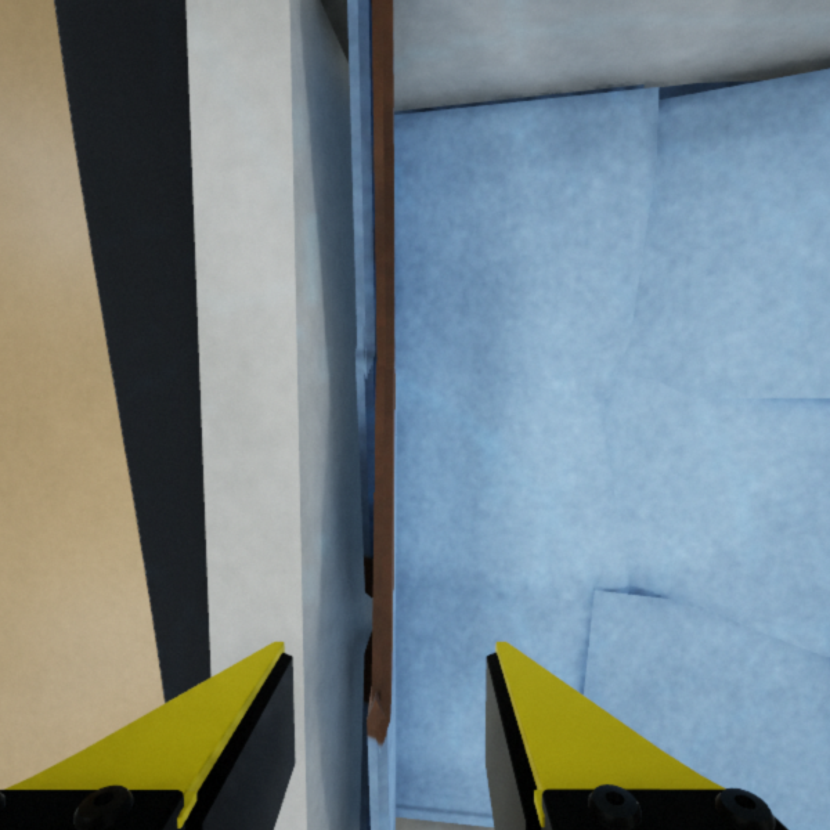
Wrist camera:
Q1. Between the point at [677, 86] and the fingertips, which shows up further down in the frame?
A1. The fingertips

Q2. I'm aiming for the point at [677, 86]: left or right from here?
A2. Right

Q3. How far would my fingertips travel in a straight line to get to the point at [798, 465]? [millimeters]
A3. 131 millimeters

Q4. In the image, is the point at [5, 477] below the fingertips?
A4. No

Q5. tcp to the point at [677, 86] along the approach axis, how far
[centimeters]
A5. 8.4 centimeters

